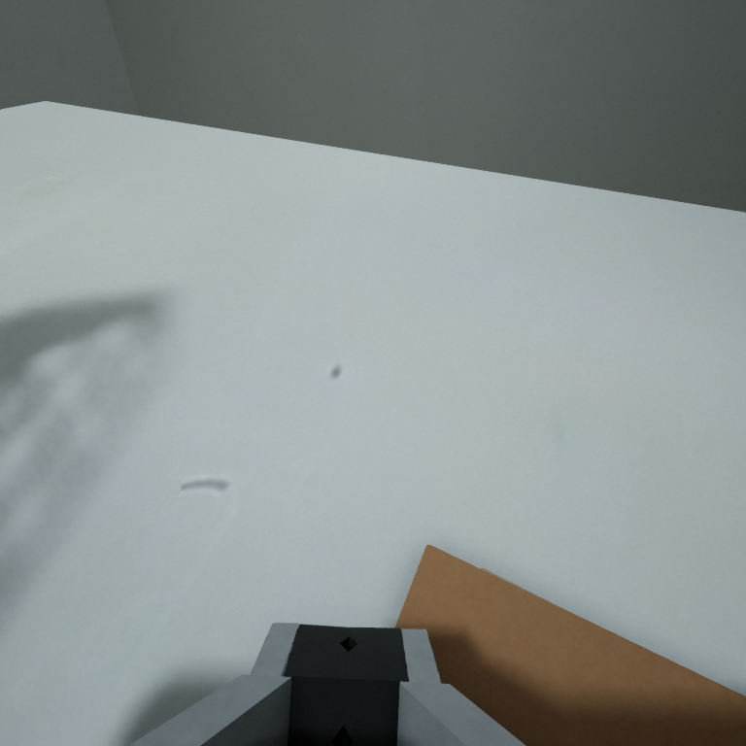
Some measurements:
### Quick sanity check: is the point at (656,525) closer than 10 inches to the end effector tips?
Yes.

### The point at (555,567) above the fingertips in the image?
Yes.

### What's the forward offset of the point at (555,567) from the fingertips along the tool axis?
2.9 inches ahead.

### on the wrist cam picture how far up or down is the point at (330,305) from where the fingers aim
Looks like 4.6 inches up.

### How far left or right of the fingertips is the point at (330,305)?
Estimate: 0.8 inches left.

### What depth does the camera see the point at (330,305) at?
Around 10.7 inches.

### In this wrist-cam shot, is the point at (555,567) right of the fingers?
Yes.

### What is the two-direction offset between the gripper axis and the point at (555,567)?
Go 3.0 inches right and 0.5 inches down.

